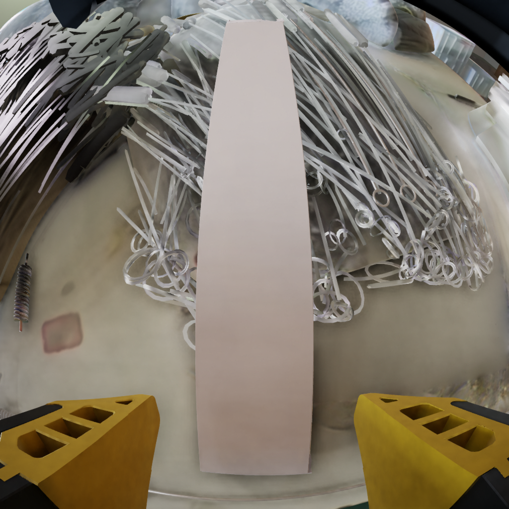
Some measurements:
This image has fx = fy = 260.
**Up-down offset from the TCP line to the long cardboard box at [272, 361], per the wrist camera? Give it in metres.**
0.007 meters up

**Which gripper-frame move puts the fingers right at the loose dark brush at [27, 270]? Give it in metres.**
0.167 meters left / 0.033 meters up / 0.063 meters forward

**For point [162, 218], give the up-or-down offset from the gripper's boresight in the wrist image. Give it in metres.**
0.064 meters up

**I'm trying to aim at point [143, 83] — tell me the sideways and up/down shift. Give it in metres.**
0.094 meters left / 0.179 meters up

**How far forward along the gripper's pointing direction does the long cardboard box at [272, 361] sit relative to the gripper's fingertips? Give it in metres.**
~0.023 meters

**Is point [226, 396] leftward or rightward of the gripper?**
left

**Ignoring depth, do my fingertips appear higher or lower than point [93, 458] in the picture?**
higher

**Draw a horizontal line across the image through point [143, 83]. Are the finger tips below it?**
yes

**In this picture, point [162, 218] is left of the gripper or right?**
left

